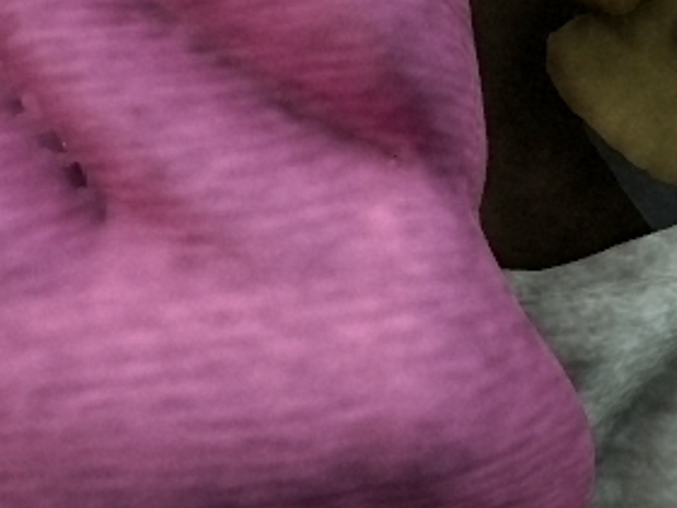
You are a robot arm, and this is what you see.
If I'm looking through this camera, how far away is the point at (363, 267)?
A: 9.2 centimeters B: 14.8 centimeters
-> A
What's the distance to the point at (303, 90) from the camera position?
A: 39.0 centimeters B: 20.1 centimeters C: 10.4 centimeters D: 5.4 centimeters
-> C
From this vantage point, how far off is the point at (163, 59)?
A: 20.1 centimeters B: 10.6 centimeters
-> B
What's the depth of the point at (255, 8) in this frame?
A: 10.2 centimeters B: 19.5 centimeters C: 5.3 centimeters
-> A
How much distance separates the camera from the point at (392, 322)?
A: 6.2 centimeters B: 12.5 centimeters C: 8.8 centimeters
-> C
